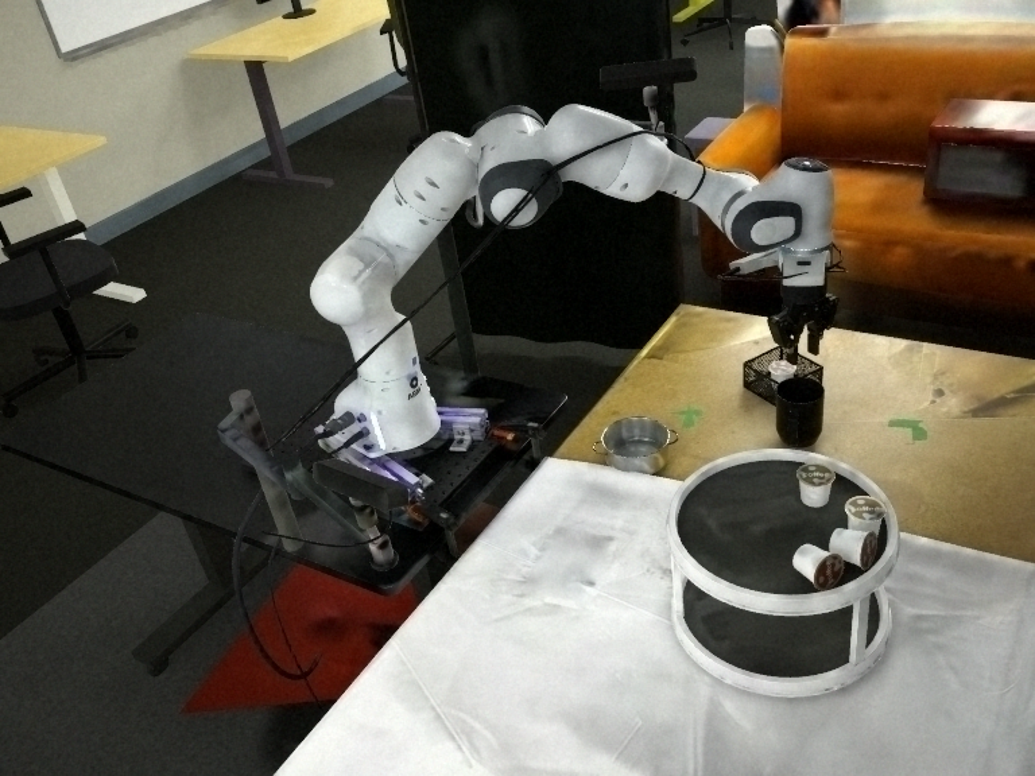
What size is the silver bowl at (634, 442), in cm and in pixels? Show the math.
True size ≈ 12.6 cm
Edge pixels: (605, 429), (667, 460)
Size in pixels = √((667 - 605)² + (460 - 429)²) = 69 px
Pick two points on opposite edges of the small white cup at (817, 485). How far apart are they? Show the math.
True size ≈ 6.1 cm
Edge pixels: (813, 462), (821, 506)
Size in pixels = √((821 - 813)² + (506 - 462)²) = 45 px
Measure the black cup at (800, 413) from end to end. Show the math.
True size ≈ 12.7 cm
Edge pixels: (800, 377), (800, 448)
Size in pixels = 448 - 377 = 71 px
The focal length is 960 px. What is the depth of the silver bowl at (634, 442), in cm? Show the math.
Distance = focal length × true size / size in pixels = 960 × 12.6 / 69 = 175.3 cm
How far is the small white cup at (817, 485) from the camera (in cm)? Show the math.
Distance = focal length × true size / size in pixels = 960 × 6.1 / 45 = 130.1 cm
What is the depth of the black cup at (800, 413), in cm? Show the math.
Distance = focal length × true size / size in pixels = 960 × 12.7 / 71 = 171.7 cm
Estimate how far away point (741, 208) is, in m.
1.482
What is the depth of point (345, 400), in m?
1.755
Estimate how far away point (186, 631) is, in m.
2.454
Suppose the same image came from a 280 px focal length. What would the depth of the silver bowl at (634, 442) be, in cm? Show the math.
Distance = focal length × true size / size in pixels = 280 × 12.6 / 69 = 51.1 cm
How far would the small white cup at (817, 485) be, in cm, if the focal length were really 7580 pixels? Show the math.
Distance = focal length × true size / size in pixels = 7580 × 6.1 / 45 = 1027.5 cm
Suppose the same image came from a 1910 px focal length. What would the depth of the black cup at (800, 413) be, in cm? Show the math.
Distance = focal length × true size / size in pixels = 1910 × 12.7 / 71 = 341.6 cm
